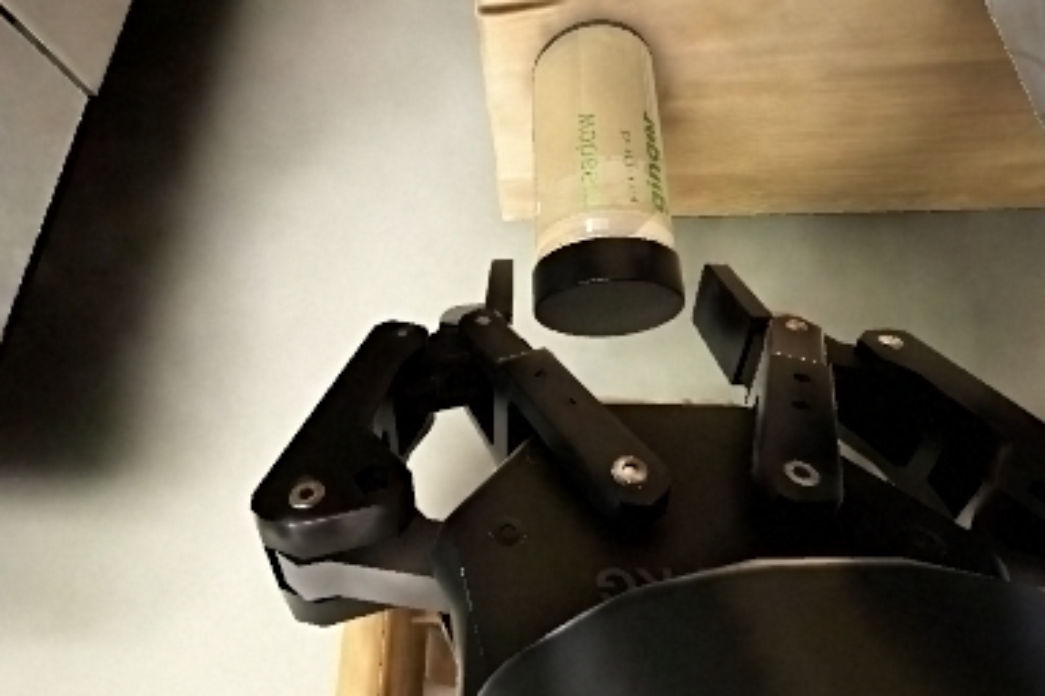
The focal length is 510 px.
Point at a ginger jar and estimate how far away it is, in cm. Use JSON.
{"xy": [612, 159], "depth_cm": 15.9}
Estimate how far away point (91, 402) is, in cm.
29.2
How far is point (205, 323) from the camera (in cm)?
30.5
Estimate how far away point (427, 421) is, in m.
0.126
